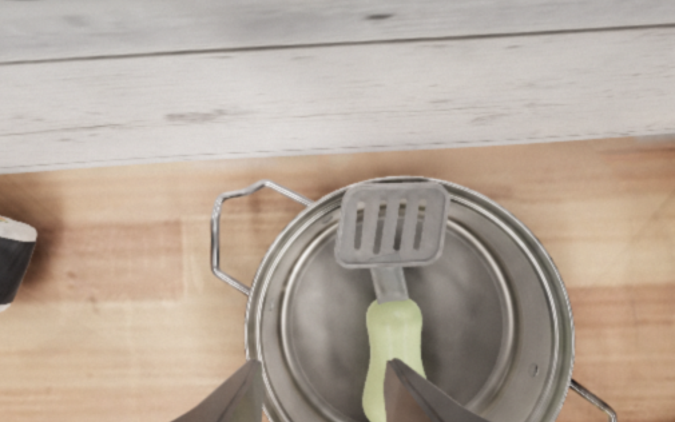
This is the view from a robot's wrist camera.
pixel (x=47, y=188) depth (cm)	20
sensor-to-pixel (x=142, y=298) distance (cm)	20
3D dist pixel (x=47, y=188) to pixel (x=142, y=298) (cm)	5
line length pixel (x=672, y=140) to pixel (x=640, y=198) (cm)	2
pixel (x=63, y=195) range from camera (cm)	20
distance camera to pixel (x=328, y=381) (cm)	20
